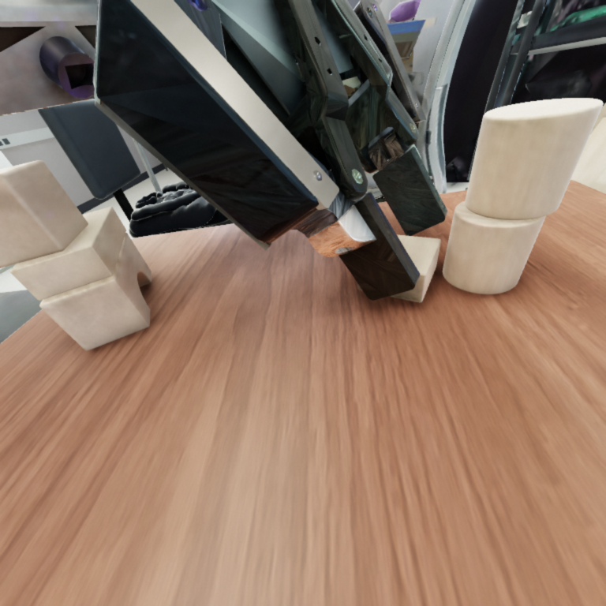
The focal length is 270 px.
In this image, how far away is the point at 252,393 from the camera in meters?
0.093

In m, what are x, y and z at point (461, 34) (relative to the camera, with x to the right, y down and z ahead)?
(0.386, -0.656, 0.658)

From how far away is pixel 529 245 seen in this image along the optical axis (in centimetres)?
9.6

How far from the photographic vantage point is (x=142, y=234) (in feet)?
3.377

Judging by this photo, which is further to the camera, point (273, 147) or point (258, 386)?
point (258, 386)

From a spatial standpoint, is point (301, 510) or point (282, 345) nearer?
point (301, 510)

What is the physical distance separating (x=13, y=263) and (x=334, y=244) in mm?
122

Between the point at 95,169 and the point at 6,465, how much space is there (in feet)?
4.189

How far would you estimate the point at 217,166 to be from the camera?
0.069 m

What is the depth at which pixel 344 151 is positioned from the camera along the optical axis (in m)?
0.081

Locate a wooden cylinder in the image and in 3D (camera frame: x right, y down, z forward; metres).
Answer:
(525,149), at (0.066, -0.045, 0.079)

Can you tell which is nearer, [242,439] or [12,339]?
[242,439]

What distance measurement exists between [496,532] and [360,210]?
88 millimetres

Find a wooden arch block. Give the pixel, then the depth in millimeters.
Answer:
[116, 305], 119 millimeters

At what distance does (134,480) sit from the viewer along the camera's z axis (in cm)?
7.7

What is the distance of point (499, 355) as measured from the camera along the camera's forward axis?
88 millimetres

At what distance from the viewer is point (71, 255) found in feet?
0.346

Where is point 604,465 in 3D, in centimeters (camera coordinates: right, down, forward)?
(6.9, 3.7, 6.2)

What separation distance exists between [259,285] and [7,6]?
0.455 ft
